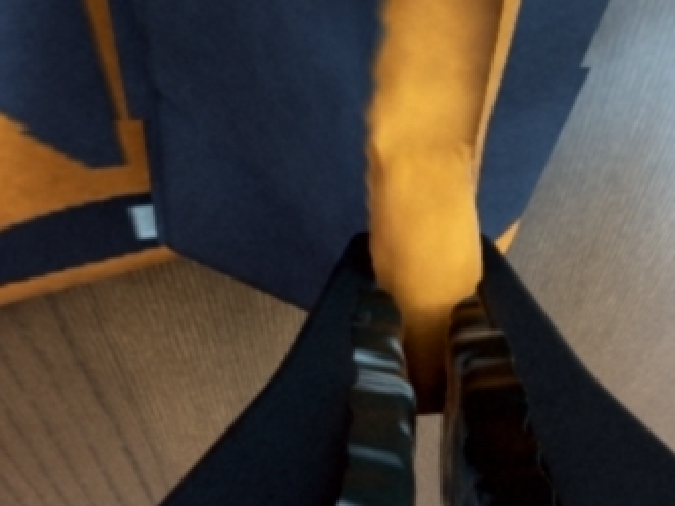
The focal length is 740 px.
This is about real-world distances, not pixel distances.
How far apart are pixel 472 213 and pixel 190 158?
0.081 meters

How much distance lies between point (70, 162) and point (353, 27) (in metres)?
0.100

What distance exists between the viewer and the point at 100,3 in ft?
0.421

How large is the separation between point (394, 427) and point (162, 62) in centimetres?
8.9

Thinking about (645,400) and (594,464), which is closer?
(594,464)

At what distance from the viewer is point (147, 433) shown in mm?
291

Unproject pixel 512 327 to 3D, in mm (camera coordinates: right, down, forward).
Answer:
(17, 7, 72)

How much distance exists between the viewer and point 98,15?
5.13 inches

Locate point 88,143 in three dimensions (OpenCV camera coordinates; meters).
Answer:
(-0.051, -0.023, 0.156)

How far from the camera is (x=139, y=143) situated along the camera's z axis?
15.8 cm

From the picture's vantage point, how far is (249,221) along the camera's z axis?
0.149 meters

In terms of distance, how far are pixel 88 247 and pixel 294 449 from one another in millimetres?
140

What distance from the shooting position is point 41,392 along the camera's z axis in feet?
0.827

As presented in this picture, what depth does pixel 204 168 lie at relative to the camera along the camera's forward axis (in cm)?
14.6

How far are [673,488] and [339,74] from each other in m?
0.053

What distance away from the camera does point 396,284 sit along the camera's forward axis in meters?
0.080

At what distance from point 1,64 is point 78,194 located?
0.126ft

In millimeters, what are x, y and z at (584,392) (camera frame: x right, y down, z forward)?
(21, 11, 62)

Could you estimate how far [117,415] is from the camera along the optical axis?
0.901 feet
